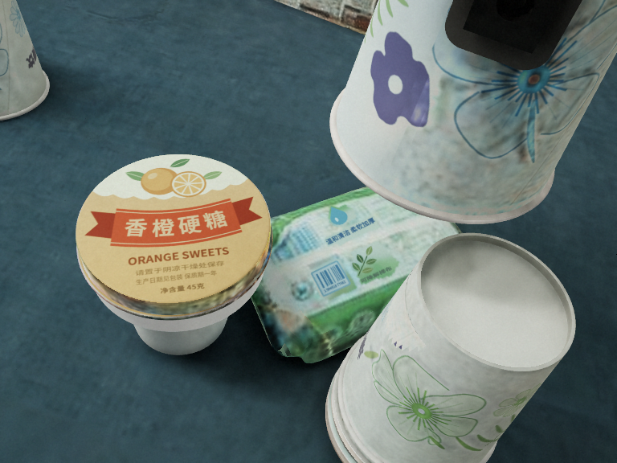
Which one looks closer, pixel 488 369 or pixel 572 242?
pixel 488 369

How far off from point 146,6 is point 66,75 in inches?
4.50

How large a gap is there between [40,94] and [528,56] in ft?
1.115

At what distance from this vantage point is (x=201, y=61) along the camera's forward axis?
1.381 ft

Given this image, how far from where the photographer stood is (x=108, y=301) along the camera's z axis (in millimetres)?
206

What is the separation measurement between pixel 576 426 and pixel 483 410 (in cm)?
12.9

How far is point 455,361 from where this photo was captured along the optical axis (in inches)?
6.53

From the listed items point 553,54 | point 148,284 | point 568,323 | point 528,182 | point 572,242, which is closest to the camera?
point 553,54

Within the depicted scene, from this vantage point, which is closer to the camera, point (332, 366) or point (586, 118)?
point (332, 366)

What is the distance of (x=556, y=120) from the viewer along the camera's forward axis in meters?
0.133

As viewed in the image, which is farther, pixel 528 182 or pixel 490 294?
pixel 490 294

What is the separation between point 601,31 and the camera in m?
0.117

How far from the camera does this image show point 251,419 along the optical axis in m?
0.249

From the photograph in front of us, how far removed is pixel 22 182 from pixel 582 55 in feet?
0.986

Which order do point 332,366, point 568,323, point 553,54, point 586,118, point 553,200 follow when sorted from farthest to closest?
point 586,118 → point 553,200 → point 332,366 → point 568,323 → point 553,54

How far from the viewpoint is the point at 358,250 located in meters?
0.278

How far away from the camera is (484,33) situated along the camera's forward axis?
10.5 cm

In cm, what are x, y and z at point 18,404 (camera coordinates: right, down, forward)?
(-12.7, 7.5, 23.7)

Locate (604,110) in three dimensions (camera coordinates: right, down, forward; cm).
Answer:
(25.4, -10.4, 46.8)

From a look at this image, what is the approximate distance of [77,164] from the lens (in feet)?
1.091

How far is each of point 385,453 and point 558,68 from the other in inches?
6.14

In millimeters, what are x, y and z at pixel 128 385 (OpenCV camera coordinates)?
(-83, 71, 250)

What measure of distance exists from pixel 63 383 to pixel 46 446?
2.8 cm
